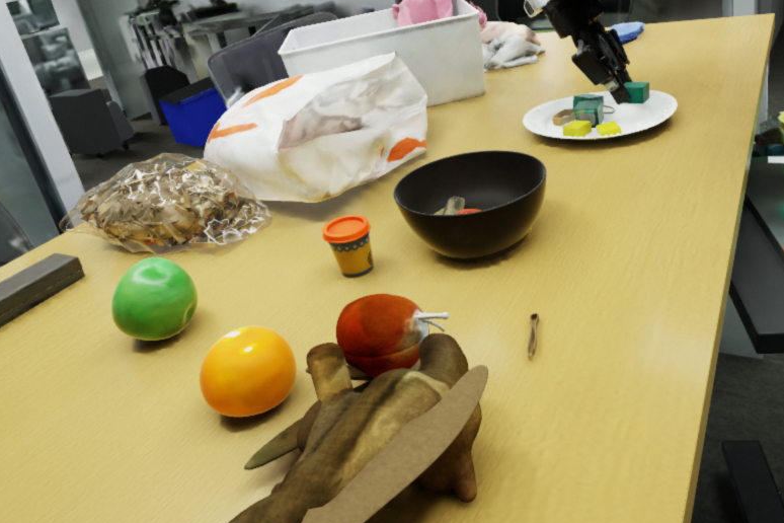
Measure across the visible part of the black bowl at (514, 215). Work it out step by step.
Real size ≈ 14.8 cm
Edges: (405, 220), (544, 192)
Size in the image = sqrt((544 - 405)^2 + (220 - 192)^2) = 142 px
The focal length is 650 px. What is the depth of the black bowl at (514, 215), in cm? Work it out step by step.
Distance from the camera = focal length * real size / size in the image = 650 * 14.8 / 142 = 67.7 cm
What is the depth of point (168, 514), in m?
0.449
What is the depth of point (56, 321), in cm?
73.6
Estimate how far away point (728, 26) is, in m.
1.378
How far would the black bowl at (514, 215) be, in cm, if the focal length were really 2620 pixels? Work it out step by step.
Distance from the camera = focal length * real size / size in the image = 2620 * 14.8 / 142 = 273.1 cm
